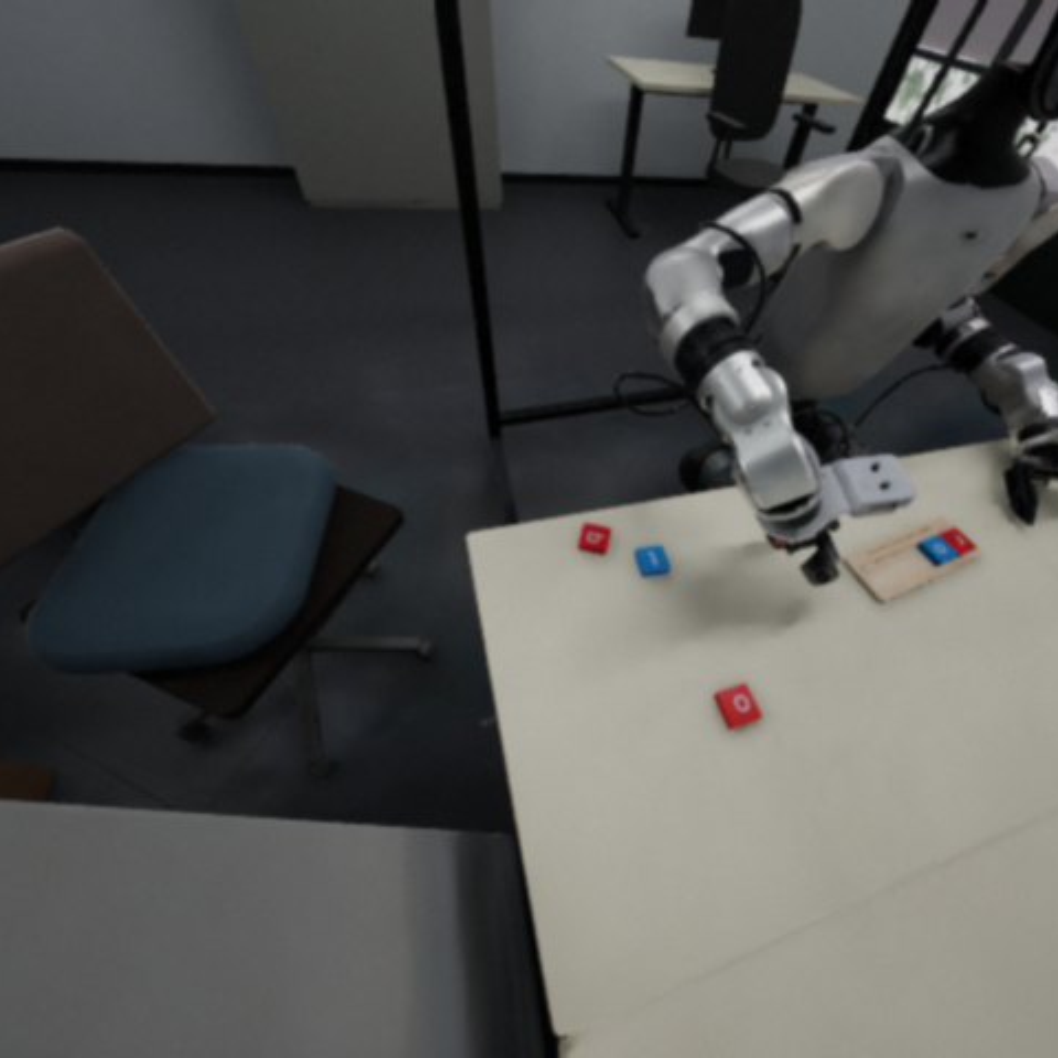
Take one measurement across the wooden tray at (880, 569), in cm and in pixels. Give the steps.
Actual size ≈ 6.7 cm
Opposite edges: (900, 533), (924, 583)
Size in pixels = sqrt((924 - 900)^2 + (583 - 533)^2) = 55 px
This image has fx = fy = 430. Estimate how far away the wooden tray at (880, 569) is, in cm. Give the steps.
Depth = focal length * actual size / size in pixels = 430 * 6.7 / 55 = 52.4 cm
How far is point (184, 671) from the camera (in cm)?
65.5
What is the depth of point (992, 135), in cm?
41.2
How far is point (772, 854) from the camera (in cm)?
33.6
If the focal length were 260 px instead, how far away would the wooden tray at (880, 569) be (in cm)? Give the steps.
Depth = focal length * actual size / size in pixels = 260 * 6.7 / 55 = 31.7 cm
